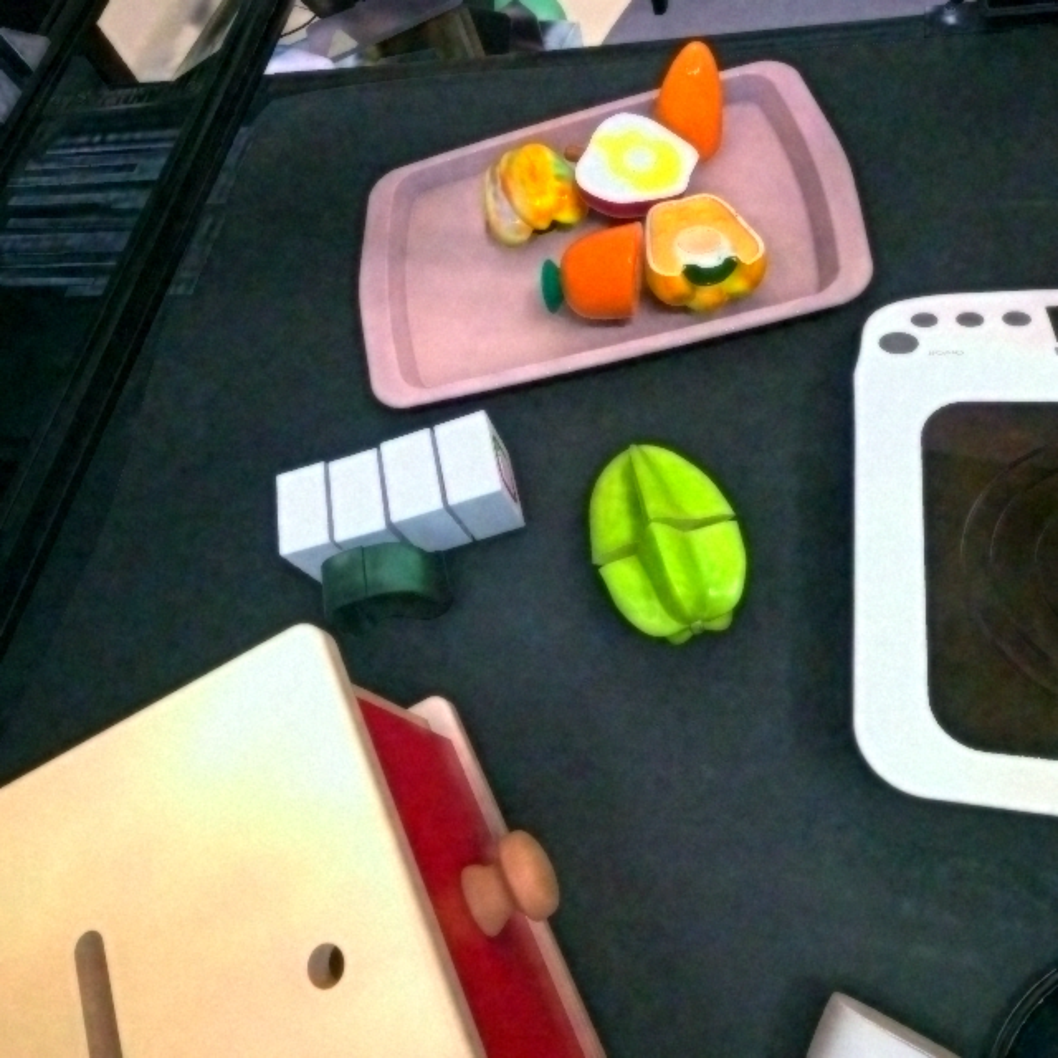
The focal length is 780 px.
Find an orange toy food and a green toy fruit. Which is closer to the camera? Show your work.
Orange toy food: at (678, 243), depth: about 32.3 cm
Green toy fruit: at (671, 561), depth: about 24.6 cm
Comparison: 24.6 < 32.3
Closer to the camera: green toy fruit
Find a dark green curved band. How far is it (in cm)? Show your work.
Position in the image: (381, 586)
Edge pixels: (324, 598), (446, 571)
Apparent size = sqrt((446 - 324)^2 + (598 - 571)^2) = 125 px
Actual size: about 4.8 cm
Depth = focal length * actual size / apparent size = 780 * 4.8 / 125 = 30.0 cm
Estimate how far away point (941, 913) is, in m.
0.231
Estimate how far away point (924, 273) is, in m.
0.317
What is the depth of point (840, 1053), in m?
0.202
